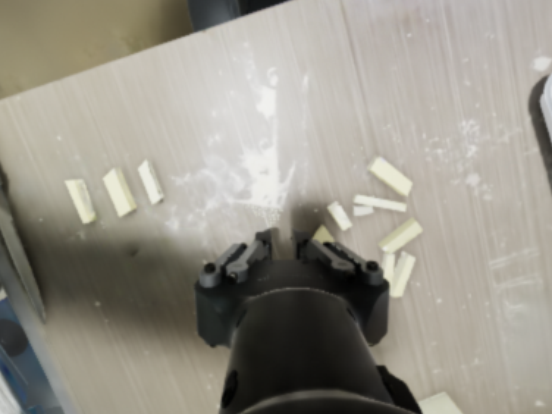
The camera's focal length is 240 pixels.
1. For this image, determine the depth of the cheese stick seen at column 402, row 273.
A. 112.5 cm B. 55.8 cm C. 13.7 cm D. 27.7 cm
D
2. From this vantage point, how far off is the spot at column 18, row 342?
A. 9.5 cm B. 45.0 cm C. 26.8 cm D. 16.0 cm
B
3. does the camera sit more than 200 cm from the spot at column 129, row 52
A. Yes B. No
B
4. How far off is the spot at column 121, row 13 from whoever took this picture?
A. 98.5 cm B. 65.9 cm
A
